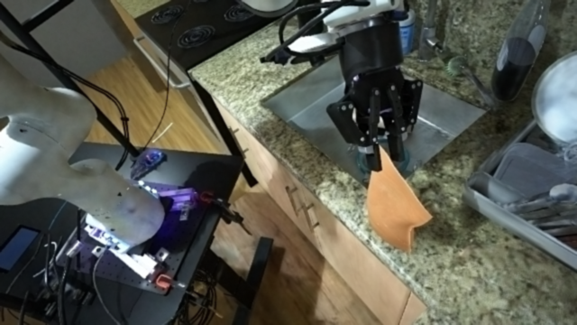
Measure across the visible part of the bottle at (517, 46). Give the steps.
Physical span ~ 8.3 cm
Endpoints: (504, 41), (537, 55)
Span in the image = sqrt((537 - 504)**2 + (55 - 41)**2) = 36 px
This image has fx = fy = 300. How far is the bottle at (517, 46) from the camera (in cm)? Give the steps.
Distance from the camera = focal length * physical span / span in the image = 300 * 8.3 / 36 = 69.2 cm
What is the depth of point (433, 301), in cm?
52.1
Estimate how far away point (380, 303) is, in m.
0.987
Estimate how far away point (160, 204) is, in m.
0.843
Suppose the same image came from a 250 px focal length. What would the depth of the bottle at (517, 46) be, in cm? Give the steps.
Distance from the camera = focal length * physical span / span in the image = 250 * 8.3 / 36 = 57.6 cm
